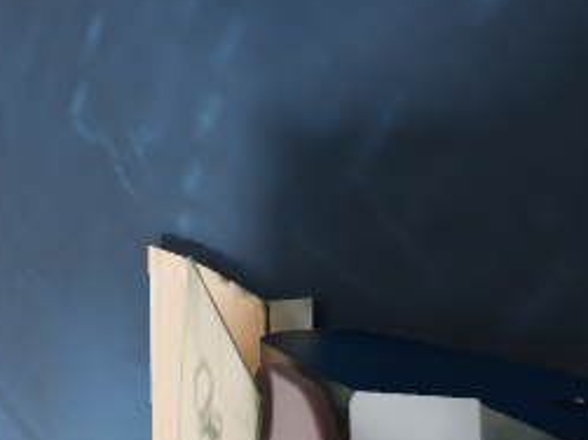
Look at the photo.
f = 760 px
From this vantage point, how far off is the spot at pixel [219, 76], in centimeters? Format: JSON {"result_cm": 14.7}
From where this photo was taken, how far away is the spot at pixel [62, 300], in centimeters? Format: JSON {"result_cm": 18.0}
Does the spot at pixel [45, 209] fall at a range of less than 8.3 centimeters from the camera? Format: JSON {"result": false}
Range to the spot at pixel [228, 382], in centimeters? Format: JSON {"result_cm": 11.9}
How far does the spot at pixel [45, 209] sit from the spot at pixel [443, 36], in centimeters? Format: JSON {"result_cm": 10.3}
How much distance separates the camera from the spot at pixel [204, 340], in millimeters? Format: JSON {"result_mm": 128}
